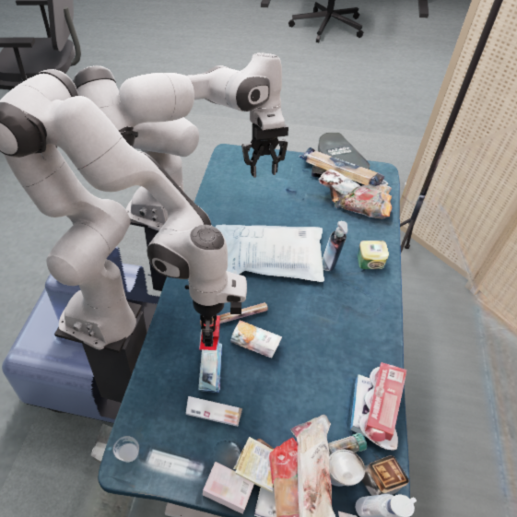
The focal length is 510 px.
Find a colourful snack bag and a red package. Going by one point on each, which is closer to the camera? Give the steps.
Colourful snack bag: pixel (369, 201), depth ~ 172.4 cm
Red package: pixel (381, 434), depth ~ 118.7 cm
Depths: 118.7 < 172.4
Closer: red package
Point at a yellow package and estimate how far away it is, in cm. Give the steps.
Location: (248, 467)
Edges: (251, 482), (269, 448)
Size in pixels = sqrt((269 - 251)**2 + (482 - 448)**2) = 38 px
Actual size ~ 9.1 cm
Distance from the camera = focal length * actual size / size in pixels = 510 * 9.1 / 38 = 122.1 cm
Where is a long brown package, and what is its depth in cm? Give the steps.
Location: (345, 167)
Edges: (304, 153), (381, 182)
Size in pixels = sqrt((381 - 304)**2 + (182 - 153)**2) = 82 px
Actual size ~ 30.2 cm
Distance from the camera = focal length * actual size / size in pixels = 510 * 30.2 / 82 = 187.8 cm
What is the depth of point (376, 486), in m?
1.111
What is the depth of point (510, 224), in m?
2.142
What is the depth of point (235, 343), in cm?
142.1
